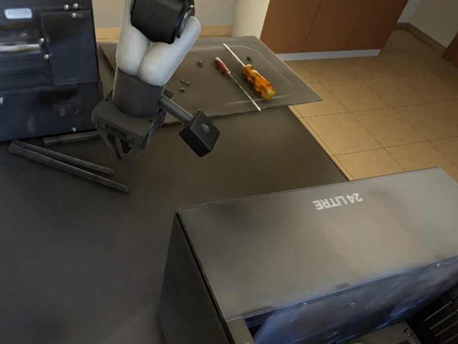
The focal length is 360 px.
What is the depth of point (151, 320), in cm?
44.4
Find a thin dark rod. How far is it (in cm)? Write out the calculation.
Pixel: (59, 163)
Endpoints: (9, 147), (128, 189)
Apparent size = sqrt((128 - 9)**2 + (189 - 147)**2) = 126 px
Real size ~ 20.8 cm
Depth = focal length * real size / apparent size = 360 * 20.8 / 126 = 59.4 cm
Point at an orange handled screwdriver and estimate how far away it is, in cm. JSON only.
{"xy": [264, 90], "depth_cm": 76.4}
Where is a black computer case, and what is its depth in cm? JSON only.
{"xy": [381, 276], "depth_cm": 29.3}
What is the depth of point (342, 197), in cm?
35.0
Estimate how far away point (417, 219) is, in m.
0.346
